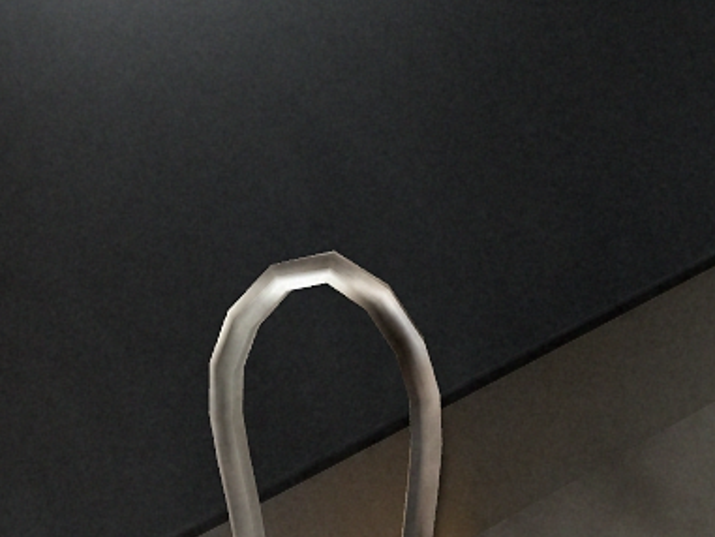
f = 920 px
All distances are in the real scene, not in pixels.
> If I drew a straight line from the point at (295, 519) to the point at (64, 177), how long would it be?
Roughly 0.099 m.
> If I drew a straight line from the point at (235, 423) to the point at (117, 288), how long would it be?
Roughly 0.111 m.
> If I drew a straight line from the point at (603, 423) to the point at (276, 2), how long would it be?
Roughly 0.178 m.
